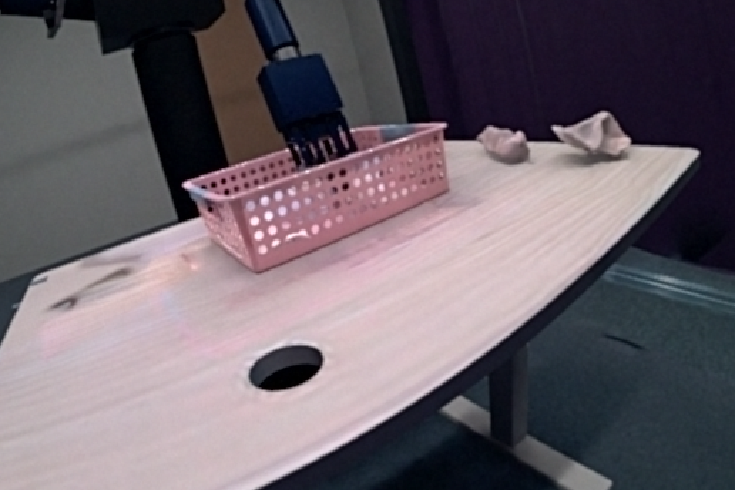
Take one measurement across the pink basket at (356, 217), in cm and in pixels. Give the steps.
True span ≈ 30.5 cm
Edge pixels: (208, 233), (445, 153)
Apparent span = sqrt((445 - 208)^2 + (233 - 153)^2) = 250 px
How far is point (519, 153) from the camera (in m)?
0.566
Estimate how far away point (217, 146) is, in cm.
98.9
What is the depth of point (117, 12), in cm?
82.8
